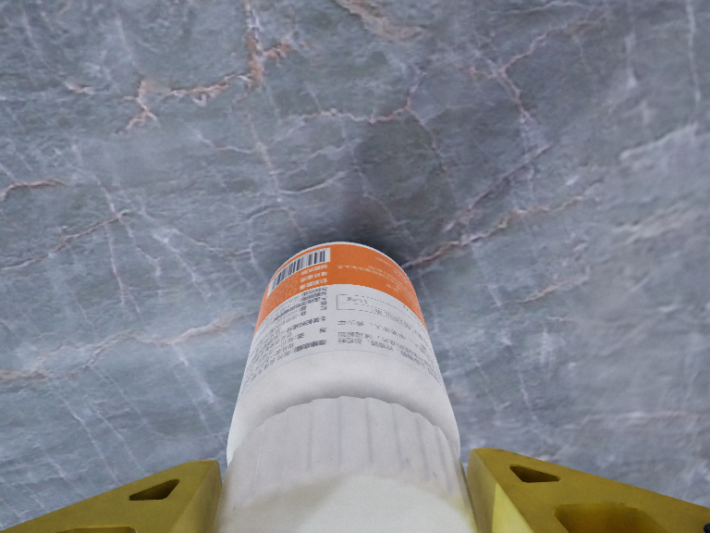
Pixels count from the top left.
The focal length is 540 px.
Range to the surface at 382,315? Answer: Approx. 11.0 cm
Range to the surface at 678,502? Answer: Approx. 6.7 cm
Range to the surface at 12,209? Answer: Approx. 14.9 cm
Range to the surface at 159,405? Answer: Approx. 17.7 cm
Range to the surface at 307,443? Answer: Approx. 7.7 cm
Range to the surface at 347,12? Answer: Approx. 13.1 cm
